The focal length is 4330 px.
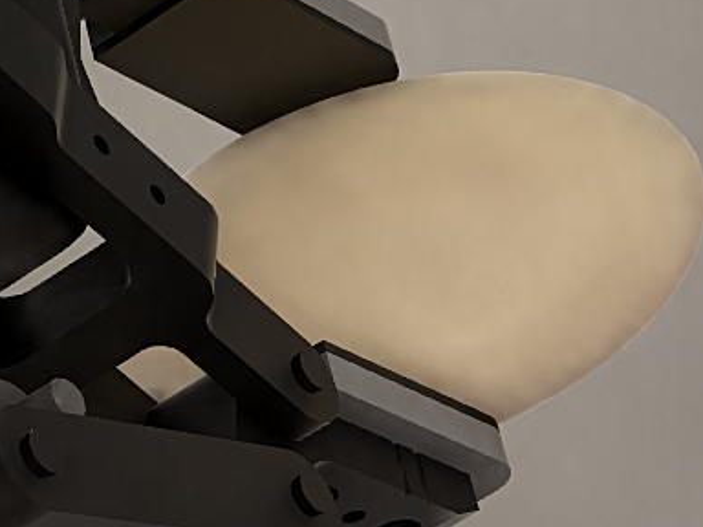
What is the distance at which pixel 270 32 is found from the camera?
0.536 metres

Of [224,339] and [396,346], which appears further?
[396,346]

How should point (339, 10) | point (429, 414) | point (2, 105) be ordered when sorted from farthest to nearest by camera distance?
1. point (339, 10)
2. point (429, 414)
3. point (2, 105)

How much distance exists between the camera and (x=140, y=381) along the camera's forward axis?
0.525m

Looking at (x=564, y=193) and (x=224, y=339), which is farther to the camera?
(x=564, y=193)

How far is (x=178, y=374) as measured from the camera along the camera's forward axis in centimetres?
52.2

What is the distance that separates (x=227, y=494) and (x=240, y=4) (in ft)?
0.297

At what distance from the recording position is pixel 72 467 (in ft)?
1.433

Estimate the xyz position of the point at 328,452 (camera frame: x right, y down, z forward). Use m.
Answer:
(-0.003, 0.021, 0.491)

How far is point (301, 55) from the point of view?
1.777ft

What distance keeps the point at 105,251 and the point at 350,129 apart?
2.67 inches

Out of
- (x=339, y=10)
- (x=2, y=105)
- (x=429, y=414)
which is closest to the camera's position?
(x=2, y=105)

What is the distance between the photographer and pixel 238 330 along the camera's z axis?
0.478 meters

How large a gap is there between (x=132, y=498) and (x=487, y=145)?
4.13 inches

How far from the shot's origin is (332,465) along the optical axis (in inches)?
19.37

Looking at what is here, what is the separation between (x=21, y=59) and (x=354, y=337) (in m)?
0.078

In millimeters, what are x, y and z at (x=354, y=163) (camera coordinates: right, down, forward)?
(0, -12, 534)

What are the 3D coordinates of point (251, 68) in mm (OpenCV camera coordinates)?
(-12, -24, 541)

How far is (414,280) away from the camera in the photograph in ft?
1.704

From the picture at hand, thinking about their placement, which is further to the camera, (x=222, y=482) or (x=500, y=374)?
(x=500, y=374)

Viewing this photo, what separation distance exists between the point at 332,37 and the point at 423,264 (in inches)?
1.41

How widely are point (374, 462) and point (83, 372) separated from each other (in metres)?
0.040

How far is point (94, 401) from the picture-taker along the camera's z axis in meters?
0.485
